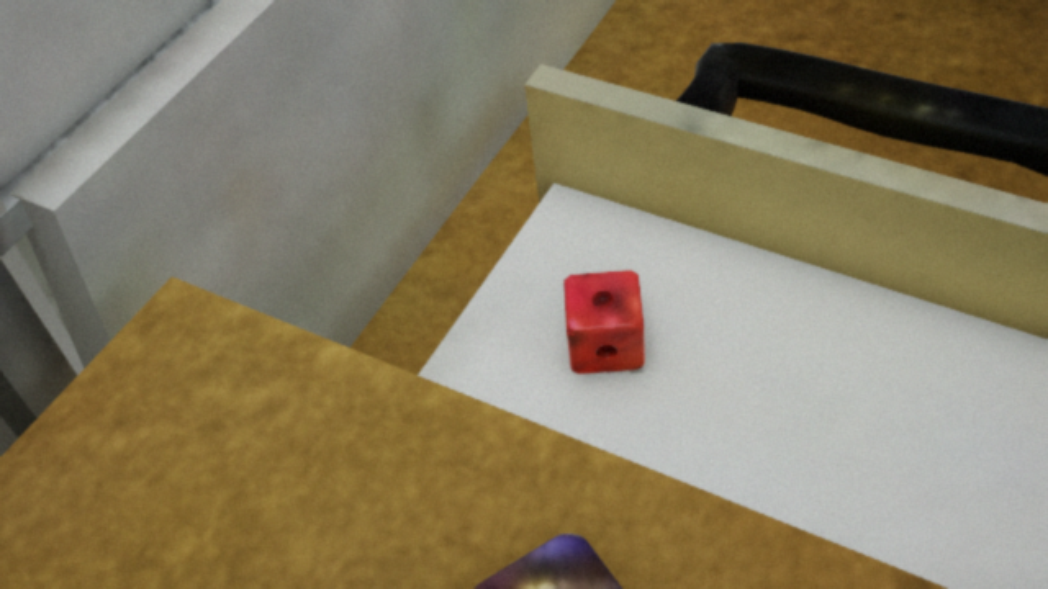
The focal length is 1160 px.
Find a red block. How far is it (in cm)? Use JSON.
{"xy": [593, 313], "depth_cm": 50.2}
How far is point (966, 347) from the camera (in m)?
0.513
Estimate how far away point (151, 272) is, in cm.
47.4
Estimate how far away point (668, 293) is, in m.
0.548
